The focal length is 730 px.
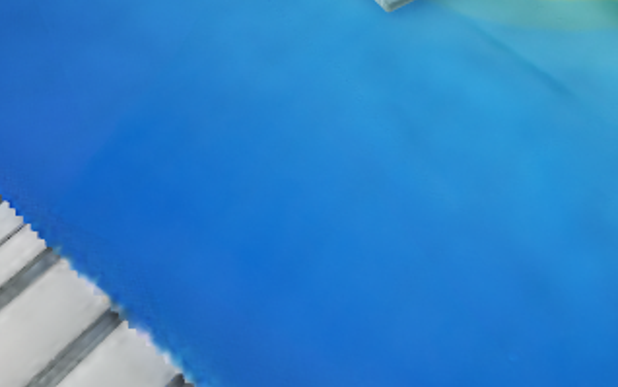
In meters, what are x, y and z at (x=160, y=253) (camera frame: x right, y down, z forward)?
(-0.056, 0.023, 0.298)

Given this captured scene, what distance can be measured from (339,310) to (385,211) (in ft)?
0.150

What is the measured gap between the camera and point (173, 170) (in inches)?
12.60

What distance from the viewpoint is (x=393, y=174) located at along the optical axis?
0.304 meters

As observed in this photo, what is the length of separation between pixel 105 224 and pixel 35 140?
0.190 feet

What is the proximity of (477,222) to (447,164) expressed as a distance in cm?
3.0

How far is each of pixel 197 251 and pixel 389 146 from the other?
0.089 meters

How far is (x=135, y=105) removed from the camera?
0.343 meters

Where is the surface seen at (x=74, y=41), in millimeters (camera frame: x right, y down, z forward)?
(-110, -73, 370)

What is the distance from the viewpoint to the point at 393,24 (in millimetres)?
351

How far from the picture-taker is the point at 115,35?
36.9 cm

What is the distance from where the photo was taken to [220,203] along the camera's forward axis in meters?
0.308

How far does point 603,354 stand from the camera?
251mm

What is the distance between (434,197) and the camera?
0.296 meters

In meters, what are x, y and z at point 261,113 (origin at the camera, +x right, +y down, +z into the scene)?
(-0.020, -0.035, 0.330)

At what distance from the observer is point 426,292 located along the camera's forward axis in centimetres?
27.4
